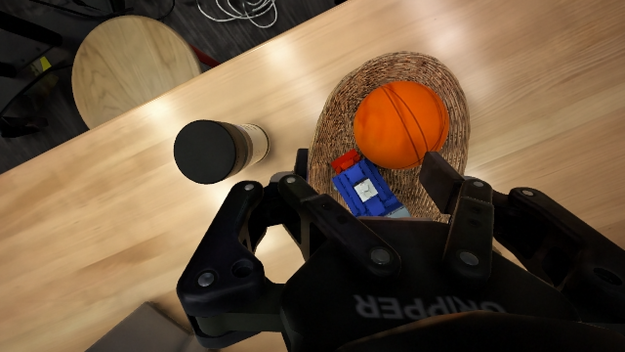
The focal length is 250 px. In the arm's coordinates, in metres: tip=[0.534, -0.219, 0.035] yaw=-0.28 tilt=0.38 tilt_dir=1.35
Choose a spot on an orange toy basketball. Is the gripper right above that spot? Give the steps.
Orange toy basketball: at (383, 115)
Going straight down, the gripper lands at: (345, 147)
Gap right in the image ≈ 0.024 m
Gap up in the image ≈ 0.031 m
Image right, in the arm's axes = (cos(yaw), sin(yaw)) = (cos(-0.28), sin(-0.28)) = (0.961, -0.276)
Image up, in the arm's axes = (-sin(yaw), cos(yaw)) = (0.276, 0.961)
Move = gap right × image right + gap up × image up = 0.024 × (0.961, -0.276) + 0.031 × (0.276, 0.961) = (0.032, 0.023) m
Target = tip + move = (0.534, -0.219) + (0.032, 0.023) = (0.566, -0.196) m
Distance to move = √(0.032² + 0.023²) = 0.039 m
Lined up (within 0.02 m)? 0.039 ≥ 0.02, so no
